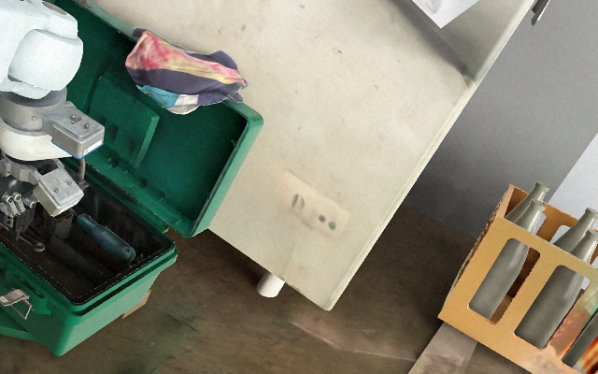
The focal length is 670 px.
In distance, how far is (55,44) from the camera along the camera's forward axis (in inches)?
26.77

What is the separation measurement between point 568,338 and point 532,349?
0.07 meters

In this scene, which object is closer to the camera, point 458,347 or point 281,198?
point 281,198

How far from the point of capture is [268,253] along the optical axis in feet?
3.90

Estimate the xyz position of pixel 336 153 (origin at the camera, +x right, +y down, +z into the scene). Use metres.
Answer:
(0.061, -0.054, 1.082)

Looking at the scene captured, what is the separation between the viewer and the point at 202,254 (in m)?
1.37

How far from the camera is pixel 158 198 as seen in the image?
112.8 centimetres

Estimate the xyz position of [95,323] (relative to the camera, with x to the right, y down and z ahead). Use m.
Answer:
(-0.305, 0.206, 1.001)

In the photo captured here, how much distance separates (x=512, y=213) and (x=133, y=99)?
88.9 cm

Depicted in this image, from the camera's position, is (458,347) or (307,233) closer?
(307,233)

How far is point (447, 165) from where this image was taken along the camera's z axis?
1.88 meters

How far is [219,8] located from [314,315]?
2.012 ft

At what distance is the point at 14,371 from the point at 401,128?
67.0 centimetres

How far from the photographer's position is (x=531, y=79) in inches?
68.15

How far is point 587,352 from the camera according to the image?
1330 millimetres

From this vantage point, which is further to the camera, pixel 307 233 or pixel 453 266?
pixel 453 266

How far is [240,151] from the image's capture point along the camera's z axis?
1033 millimetres
